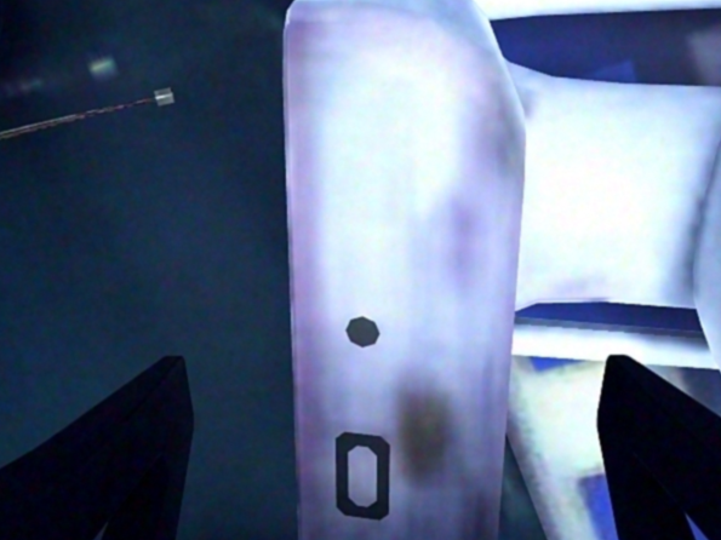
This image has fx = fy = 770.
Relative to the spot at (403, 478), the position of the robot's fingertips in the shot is higher.
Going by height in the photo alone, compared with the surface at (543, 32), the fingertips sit lower.
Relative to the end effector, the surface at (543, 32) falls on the right.
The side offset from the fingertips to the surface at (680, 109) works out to 2.4in right.
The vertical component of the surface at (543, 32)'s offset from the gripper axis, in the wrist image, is 1.0in up.
